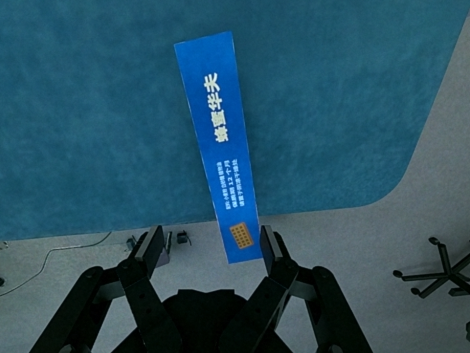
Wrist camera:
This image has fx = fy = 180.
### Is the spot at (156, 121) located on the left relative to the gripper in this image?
yes

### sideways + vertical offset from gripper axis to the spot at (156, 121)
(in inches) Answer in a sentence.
The sideways and vertical offset from the gripper's axis to the spot at (156, 121) is 2.9 inches to the left and 3.2 inches up.

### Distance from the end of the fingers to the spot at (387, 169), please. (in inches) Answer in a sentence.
The spot at (387, 169) lies roughly 11.8 inches from the fingertips.

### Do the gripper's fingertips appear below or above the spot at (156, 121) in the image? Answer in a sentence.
In the image, the gripper's fingertips are below the spot at (156, 121).

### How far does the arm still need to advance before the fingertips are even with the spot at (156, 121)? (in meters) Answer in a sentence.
The approach-axis offset between the TCP and the spot at (156, 121) is 0.113 meters.

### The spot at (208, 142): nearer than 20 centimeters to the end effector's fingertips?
yes

